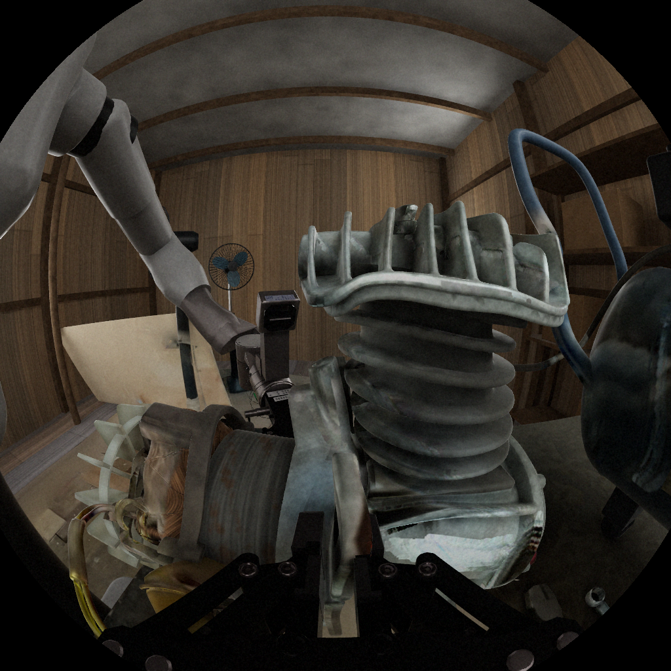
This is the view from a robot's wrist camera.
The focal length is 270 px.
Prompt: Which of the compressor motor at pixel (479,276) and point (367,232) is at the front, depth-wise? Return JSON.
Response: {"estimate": "compressor motor at pixel (479,276)"}

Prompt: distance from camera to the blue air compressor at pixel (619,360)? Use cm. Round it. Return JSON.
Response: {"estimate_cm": 12}

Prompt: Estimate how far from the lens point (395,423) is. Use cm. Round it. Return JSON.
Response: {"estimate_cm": 11}

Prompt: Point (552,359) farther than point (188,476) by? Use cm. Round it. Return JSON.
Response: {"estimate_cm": 12}

